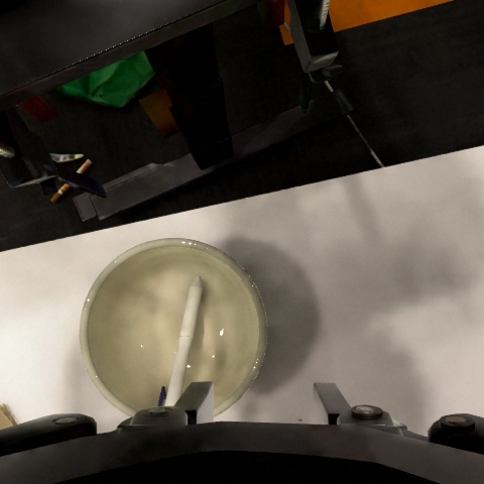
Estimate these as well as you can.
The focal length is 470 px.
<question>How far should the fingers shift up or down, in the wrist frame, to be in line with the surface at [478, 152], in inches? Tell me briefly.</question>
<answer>5.8 inches up.</answer>
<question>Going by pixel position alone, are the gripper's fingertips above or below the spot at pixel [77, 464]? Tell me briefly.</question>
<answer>The gripper's fingertips appear above the spot at pixel [77, 464] in the picture.</answer>
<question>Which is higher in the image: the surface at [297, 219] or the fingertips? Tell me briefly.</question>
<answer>The surface at [297, 219] is higher in the image.</answer>
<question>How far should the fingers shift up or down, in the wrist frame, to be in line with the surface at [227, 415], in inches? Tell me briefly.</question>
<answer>2.8 inches down.</answer>
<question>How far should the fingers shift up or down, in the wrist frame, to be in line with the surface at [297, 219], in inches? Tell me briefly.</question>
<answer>3.6 inches up.</answer>
